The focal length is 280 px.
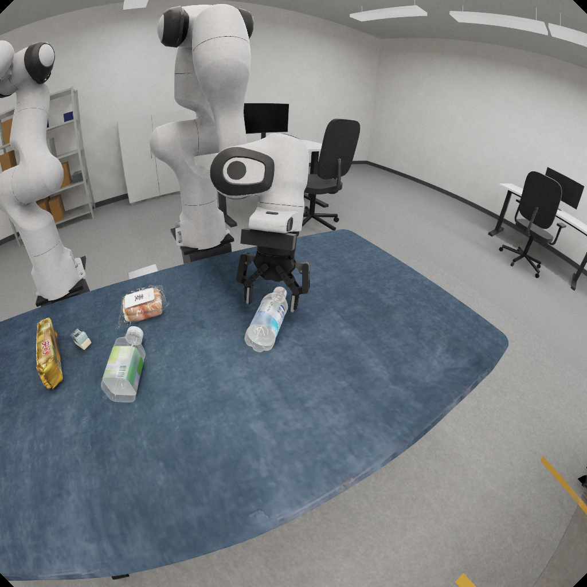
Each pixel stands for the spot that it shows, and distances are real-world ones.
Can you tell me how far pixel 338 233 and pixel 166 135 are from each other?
0.643m

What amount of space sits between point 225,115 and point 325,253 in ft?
1.630

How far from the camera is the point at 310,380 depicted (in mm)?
482

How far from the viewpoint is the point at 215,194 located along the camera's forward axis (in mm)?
781

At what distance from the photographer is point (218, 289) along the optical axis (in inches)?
26.66

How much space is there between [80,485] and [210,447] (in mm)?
236

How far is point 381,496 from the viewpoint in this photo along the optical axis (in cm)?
88.9

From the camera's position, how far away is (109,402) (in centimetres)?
40.2

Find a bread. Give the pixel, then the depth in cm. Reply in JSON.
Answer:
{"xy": [133, 311], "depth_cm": 54.5}

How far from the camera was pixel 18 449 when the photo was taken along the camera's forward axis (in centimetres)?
27.4

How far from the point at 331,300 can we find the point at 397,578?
108.4 centimetres

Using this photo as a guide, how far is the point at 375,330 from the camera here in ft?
1.934

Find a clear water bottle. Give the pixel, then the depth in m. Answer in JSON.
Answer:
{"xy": [265, 339], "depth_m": 0.495}

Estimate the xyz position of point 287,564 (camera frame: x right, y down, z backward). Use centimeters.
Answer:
(-2.2, 97.5, -66.8)

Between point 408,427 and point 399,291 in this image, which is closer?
point 408,427

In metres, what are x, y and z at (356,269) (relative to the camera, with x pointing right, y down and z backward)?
(0.179, -0.069, -0.780)

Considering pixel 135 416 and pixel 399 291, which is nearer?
pixel 135 416

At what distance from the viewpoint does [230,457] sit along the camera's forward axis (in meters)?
0.360

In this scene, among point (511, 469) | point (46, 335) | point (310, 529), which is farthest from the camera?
point (511, 469)
